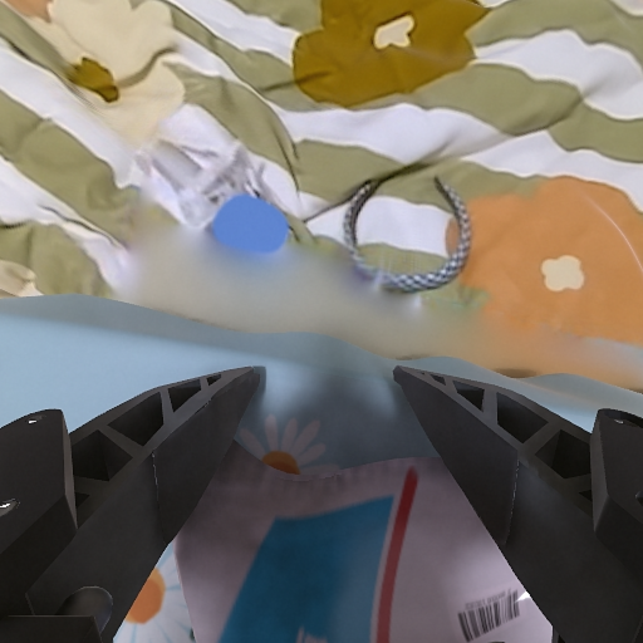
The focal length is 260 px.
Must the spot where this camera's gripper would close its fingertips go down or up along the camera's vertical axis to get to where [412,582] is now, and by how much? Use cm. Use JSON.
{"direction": "down", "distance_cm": 5.5}

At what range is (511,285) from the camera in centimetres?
30.9

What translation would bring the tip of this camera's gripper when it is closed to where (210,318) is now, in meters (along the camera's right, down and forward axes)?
(-0.132, -0.028, 0.193)

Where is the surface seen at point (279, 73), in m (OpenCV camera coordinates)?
(-0.057, -0.338, 0.358)

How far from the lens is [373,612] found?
7.4 centimetres

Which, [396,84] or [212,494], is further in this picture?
[396,84]

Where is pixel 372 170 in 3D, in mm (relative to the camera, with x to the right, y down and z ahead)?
(63, -187, 325)

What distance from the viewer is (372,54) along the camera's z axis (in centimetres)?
35.4

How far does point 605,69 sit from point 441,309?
384mm

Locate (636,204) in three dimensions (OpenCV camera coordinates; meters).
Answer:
(0.397, -0.148, 0.332)

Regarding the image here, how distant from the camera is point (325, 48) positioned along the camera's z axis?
0.372m

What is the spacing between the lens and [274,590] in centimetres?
7.2

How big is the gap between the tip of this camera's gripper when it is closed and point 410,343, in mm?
219

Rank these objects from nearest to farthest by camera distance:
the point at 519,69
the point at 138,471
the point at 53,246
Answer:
1. the point at 138,471
2. the point at 53,246
3. the point at 519,69

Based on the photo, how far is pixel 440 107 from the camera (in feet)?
1.024

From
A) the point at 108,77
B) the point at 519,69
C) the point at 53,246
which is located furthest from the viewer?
the point at 108,77

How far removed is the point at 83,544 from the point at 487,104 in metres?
0.466

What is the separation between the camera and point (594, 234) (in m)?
0.303

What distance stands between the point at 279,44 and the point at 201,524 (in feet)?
1.725

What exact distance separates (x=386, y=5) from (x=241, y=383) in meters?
0.527

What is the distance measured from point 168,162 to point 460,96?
35.3 centimetres

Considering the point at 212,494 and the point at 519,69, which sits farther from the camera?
the point at 519,69

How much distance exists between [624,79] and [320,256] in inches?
18.50

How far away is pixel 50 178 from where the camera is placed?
29.1cm

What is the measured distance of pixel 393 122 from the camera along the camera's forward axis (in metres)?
0.311

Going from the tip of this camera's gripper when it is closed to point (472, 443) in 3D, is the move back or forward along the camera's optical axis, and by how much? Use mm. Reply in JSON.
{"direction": "back", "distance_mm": 55}

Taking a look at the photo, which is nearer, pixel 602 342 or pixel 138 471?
pixel 138 471
